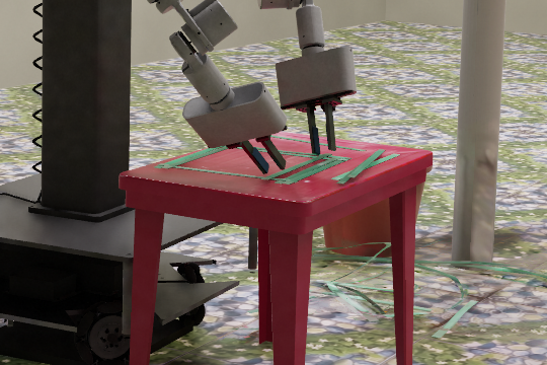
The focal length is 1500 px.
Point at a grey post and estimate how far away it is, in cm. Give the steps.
Location: (476, 186)
Opposite edges: (459, 68), (502, 71)
Span in pixels = √((502 − 459)² + (71 − 68)²) = 43 px
True span ≈ 10.7 cm
Distance = focal length × true span / span in pixels = 1500 × 10.7 / 43 = 373.3 cm
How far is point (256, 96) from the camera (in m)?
2.57
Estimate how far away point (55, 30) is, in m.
3.05
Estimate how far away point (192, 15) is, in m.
2.52
